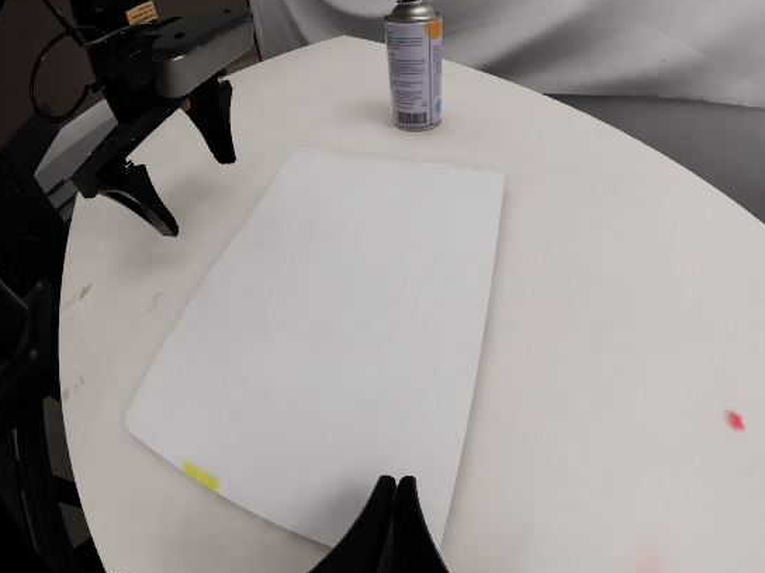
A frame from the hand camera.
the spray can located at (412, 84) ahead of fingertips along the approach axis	10.6 inches.
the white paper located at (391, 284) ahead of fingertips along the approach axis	5.2 inches.
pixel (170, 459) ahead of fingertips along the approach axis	0.9 inches.
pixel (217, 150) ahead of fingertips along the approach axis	7.3 inches.
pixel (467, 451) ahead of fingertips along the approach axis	1.9 inches.
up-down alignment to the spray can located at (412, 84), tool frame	Up by 8.7 inches.
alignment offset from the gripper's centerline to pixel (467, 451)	Right by 1.2 inches and down by 1.0 inches.
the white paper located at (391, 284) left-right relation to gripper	Left.
